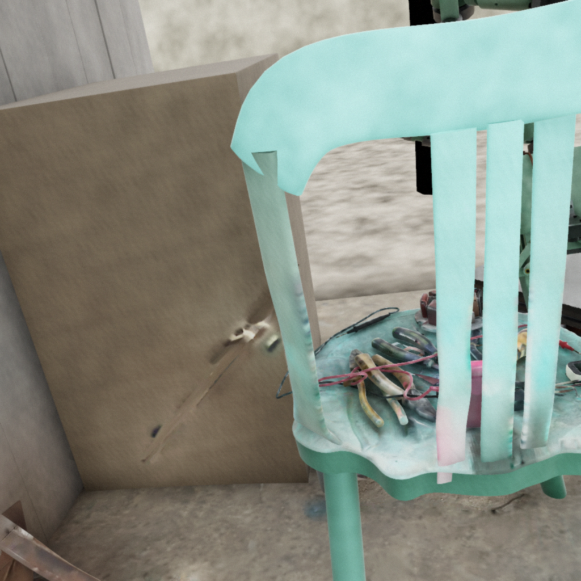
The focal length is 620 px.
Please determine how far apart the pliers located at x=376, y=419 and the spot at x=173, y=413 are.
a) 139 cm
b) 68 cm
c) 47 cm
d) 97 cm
b
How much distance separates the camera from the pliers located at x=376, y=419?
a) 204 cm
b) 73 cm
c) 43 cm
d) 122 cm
b
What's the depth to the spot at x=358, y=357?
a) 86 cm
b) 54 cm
a
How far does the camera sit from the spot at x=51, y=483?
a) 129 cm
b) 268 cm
a
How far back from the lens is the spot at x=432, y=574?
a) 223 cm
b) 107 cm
b
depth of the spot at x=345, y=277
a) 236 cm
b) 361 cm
a
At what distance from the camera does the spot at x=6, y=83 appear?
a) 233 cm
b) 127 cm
b
